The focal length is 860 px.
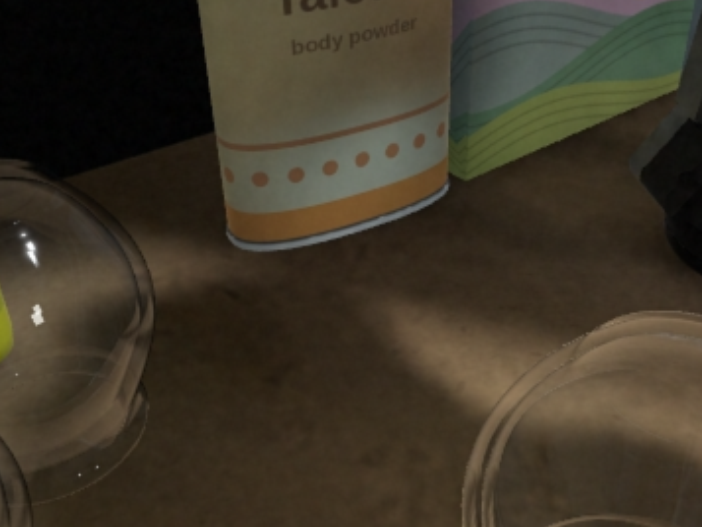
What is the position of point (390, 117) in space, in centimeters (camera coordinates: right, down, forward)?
(1.5, -5.7, 33.1)

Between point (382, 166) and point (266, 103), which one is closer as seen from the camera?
point (266, 103)

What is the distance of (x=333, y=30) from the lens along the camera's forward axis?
0.30 m

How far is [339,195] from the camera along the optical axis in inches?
13.31

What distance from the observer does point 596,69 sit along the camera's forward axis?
404 millimetres

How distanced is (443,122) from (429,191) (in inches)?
1.19

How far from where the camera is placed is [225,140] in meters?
0.32

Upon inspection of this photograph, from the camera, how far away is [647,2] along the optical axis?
0.41 metres

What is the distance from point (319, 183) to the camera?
33.1cm

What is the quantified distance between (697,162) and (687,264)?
0.16 metres

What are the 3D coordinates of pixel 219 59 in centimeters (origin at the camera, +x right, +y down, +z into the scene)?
(-4.6, -7.1, 29.9)

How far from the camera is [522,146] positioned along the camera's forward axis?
39.5cm

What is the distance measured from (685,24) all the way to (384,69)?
0.20 m

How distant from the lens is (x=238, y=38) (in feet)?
0.96

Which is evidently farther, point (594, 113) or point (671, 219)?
point (594, 113)

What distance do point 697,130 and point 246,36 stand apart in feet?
0.55

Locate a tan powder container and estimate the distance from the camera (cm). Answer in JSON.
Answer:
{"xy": [278, 12], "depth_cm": 28.9}

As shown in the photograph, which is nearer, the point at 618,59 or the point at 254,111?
the point at 254,111
